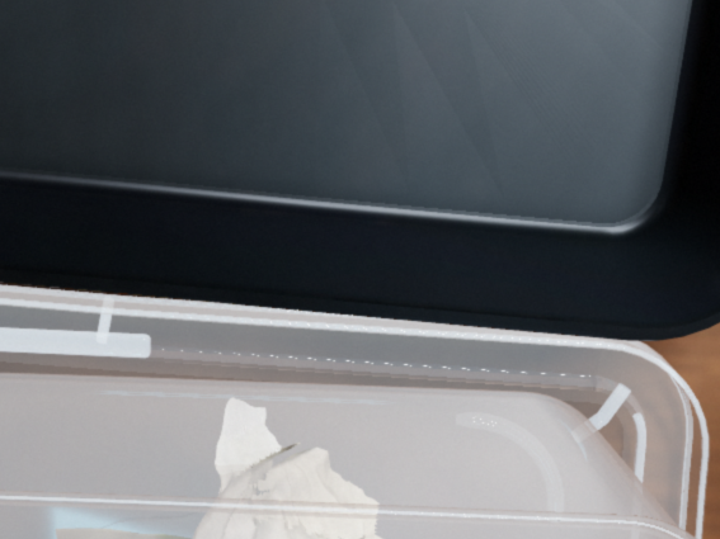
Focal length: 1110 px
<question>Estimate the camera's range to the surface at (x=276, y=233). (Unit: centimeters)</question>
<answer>Around 20.2cm.</answer>
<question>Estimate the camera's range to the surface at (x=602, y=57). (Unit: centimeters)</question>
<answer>Around 21.1cm.</answer>
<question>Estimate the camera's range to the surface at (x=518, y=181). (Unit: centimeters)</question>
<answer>Around 21.6cm.</answer>
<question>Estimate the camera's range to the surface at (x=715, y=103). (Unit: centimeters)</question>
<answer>Around 20.2cm.</answer>
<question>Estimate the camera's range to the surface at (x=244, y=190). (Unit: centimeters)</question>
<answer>Around 21.5cm.</answer>
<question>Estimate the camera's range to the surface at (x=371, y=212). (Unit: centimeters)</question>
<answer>Around 21.6cm.</answer>
